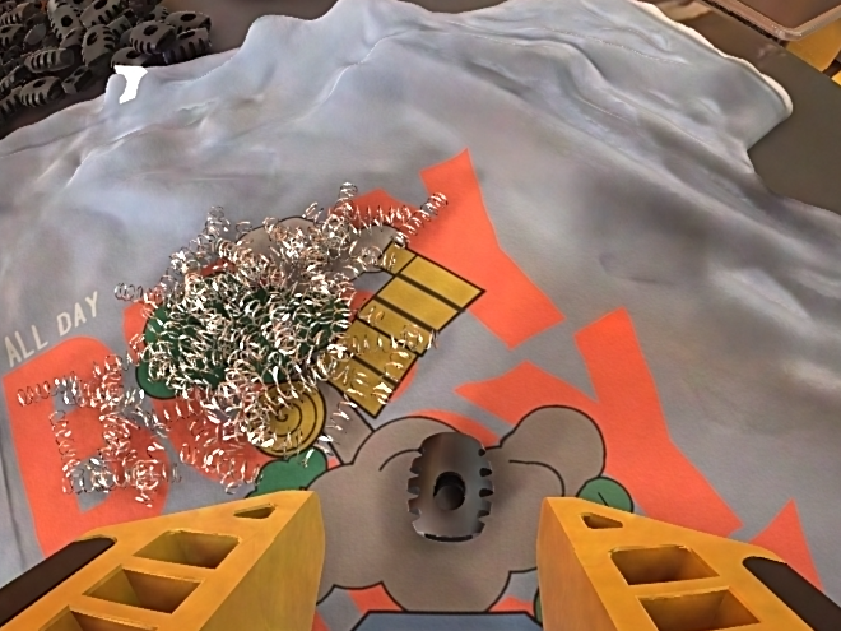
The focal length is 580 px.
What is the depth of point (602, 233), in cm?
14.9
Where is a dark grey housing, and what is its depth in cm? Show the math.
Position in the image: (436, 465)
Edge pixels: (450, 432), (450, 543)
Size in pixels = 543 − 432 = 111 px
True size ≈ 2.2 cm
Distance from the camera = focal length × true size ÷ size in pixels = 580 × 2.2 ÷ 111 = 11.5 cm
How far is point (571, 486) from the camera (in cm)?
11.6
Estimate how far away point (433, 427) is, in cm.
12.4
